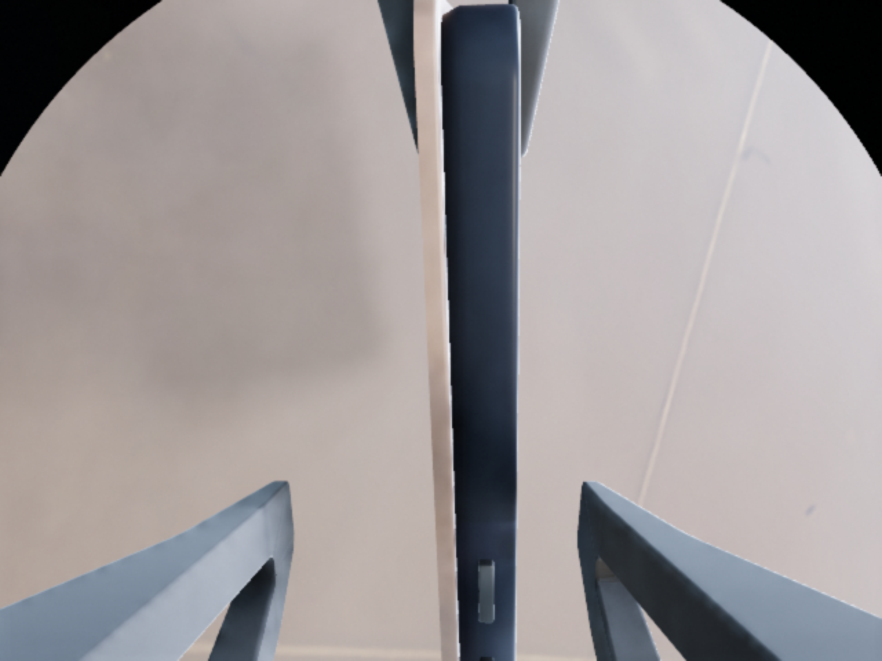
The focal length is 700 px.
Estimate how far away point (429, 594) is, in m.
0.443
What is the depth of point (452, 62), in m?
0.097
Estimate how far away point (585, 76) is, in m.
0.444
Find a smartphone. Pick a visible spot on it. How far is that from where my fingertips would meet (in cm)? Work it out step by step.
Where the fingertips would meet: pixel (435, 509), depth ≈ 13.1 cm
Smartphone: pixel (484, 456), depth ≈ 12.1 cm
Forward = object depth − fingertip depth = 12.1 − 13.1 = -1.0 cm
Right of the fingertips ≈ 0.8 cm
Down from the fingertips ≈ -1.2 cm
Distance = √(forward² + right² + down²) = √((-1.0)² + 0.8² + (-1.2)²) = 1.8 cm
